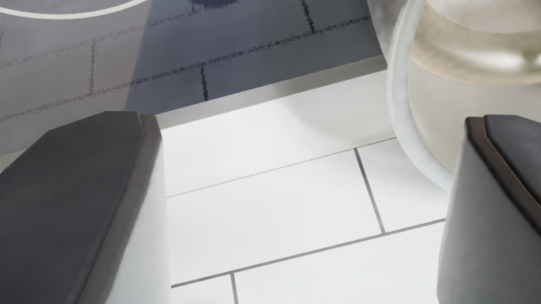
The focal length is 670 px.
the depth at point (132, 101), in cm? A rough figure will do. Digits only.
19
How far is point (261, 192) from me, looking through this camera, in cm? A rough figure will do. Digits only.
23
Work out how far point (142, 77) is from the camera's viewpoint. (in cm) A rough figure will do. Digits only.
19
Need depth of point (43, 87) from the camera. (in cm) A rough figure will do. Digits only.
18
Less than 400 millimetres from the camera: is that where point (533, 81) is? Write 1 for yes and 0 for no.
1
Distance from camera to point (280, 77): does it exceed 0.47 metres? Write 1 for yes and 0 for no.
0
